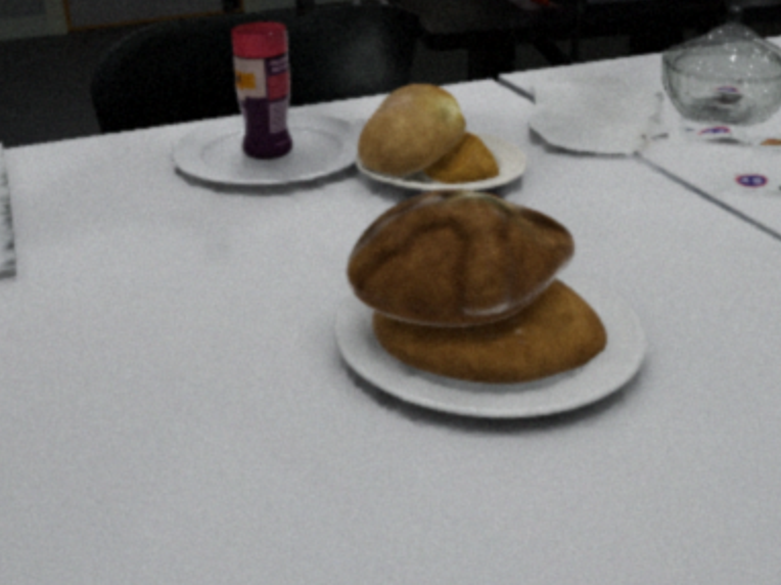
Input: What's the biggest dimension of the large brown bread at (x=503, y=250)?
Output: I make the large brown bread at (x=503, y=250) about 11.8 centimetres.
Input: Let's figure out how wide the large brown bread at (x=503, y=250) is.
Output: Looks like 8.1 centimetres.
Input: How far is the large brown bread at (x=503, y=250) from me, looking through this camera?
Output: Roughly 52.4 centimetres.
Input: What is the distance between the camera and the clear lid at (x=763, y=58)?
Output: About 89.6 centimetres from the camera.
